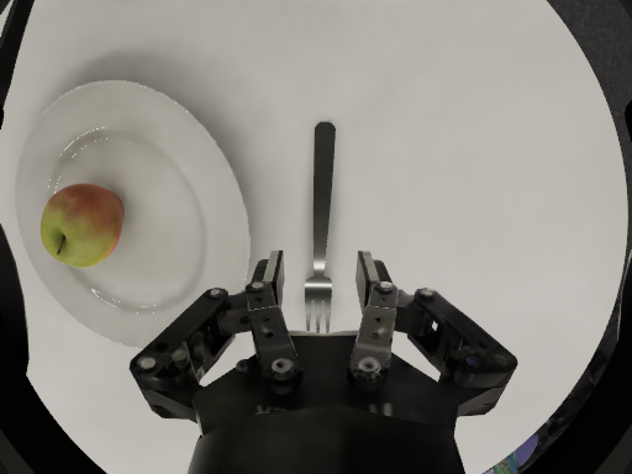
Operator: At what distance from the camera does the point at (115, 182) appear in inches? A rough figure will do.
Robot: 9
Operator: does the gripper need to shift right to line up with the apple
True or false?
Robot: False
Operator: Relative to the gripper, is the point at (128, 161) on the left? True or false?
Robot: True
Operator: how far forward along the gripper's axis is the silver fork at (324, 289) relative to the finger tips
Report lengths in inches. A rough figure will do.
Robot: 3
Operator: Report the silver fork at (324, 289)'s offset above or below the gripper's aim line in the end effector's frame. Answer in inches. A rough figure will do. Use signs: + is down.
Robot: 3
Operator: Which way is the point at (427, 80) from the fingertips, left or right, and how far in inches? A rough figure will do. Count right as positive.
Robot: 3
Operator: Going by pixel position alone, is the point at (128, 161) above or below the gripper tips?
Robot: Above
